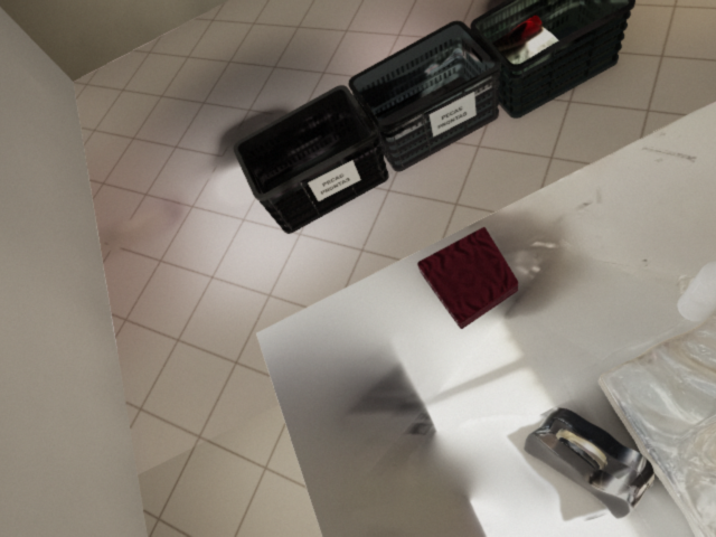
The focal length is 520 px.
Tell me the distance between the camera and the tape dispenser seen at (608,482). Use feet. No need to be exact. About 3 ft
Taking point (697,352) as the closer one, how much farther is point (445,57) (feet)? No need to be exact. About 5 ft
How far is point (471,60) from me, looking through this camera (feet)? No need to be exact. About 7 ft
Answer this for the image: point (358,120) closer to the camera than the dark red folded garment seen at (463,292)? Nope
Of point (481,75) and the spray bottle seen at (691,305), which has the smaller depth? The spray bottle seen at (691,305)
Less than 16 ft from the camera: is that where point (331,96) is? Yep
